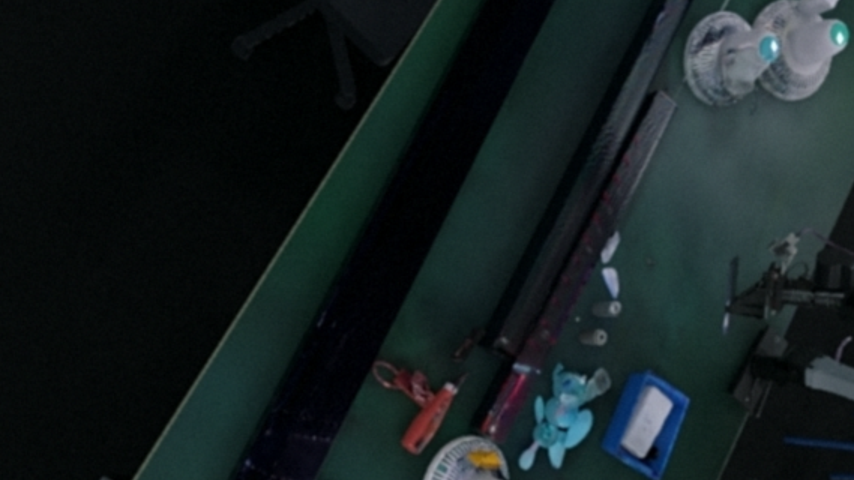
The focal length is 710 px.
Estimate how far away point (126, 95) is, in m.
1.97
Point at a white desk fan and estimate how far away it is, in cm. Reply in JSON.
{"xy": [806, 65], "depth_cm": 176.2}
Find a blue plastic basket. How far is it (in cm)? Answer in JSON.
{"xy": [671, 428], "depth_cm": 158.0}
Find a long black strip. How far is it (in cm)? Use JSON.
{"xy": [399, 278], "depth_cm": 135.9}
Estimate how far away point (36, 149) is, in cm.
188.2
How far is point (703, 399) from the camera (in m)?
1.67
